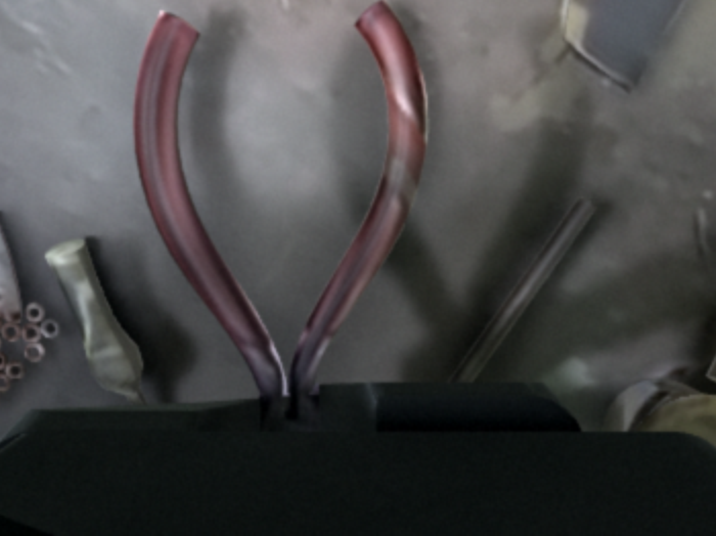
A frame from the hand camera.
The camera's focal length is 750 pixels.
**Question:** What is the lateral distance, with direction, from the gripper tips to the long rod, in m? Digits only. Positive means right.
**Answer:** +0.039

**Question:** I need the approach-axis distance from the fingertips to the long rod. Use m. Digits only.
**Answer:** 0.021

